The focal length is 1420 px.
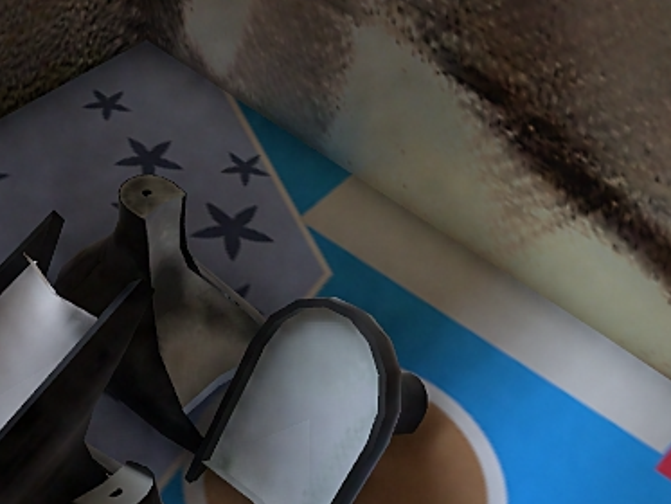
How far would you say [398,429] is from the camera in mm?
350

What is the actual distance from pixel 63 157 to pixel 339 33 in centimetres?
9.1

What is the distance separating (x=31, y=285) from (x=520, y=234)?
15.7cm

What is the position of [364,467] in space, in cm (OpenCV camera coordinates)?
(0.6, 4.7, 31.2)

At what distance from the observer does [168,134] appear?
43.3 centimetres

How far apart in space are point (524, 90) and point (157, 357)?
0.377ft

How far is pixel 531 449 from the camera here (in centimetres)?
35.6

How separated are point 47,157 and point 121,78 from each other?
0.145 ft

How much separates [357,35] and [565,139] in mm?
71

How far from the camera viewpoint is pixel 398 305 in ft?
1.275

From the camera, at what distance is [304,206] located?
0.415 metres

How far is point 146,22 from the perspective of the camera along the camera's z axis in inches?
18.21

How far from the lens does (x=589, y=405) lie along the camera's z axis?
368 millimetres

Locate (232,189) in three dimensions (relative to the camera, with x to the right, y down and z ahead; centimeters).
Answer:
(-3.0, -1.8, 41.7)

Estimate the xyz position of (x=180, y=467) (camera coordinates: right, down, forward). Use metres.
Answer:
(-0.037, 0.052, 0.344)

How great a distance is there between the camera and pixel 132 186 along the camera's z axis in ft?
1.126

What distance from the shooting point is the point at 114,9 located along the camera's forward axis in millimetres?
448
